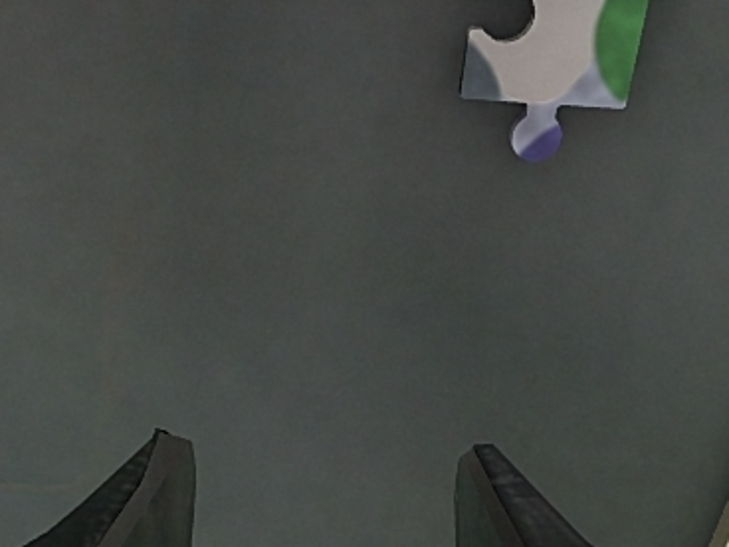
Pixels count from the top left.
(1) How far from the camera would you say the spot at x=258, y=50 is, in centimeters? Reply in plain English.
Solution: Looking through the camera, the spot at x=258, y=50 is about 18.8 centimeters away.
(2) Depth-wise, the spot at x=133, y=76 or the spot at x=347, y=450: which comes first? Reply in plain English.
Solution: Comparing the spot at x=133, y=76 and the spot at x=347, y=450, the smaller distance from the camera belongs to the spot at x=133, y=76.
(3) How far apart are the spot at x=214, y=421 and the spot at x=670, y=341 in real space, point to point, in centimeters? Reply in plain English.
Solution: Taking depth into account, the spot at x=214, y=421 and the spot at x=670, y=341 are 9.5 centimeters apart.
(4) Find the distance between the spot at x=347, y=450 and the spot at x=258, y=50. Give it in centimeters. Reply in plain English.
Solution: The estimated distance from the spot at x=258, y=50 to the spot at x=347, y=450 is 8.7 centimeters.
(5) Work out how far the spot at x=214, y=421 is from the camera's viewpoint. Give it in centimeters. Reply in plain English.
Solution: The photo places the spot at x=214, y=421 at a depth of 22.2 centimeters.
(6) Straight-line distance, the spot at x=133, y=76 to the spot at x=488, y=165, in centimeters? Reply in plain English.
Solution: The vector from the spot at x=133, y=76 to the spot at x=488, y=165 has a length of 6.6 centimeters.
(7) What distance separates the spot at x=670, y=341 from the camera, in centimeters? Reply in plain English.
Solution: Measured from the camera, the spot at x=670, y=341 is 22.2 centimeters away.
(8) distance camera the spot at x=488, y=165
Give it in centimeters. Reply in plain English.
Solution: The camera is separated from the spot at x=488, y=165 by 20.2 centimeters.
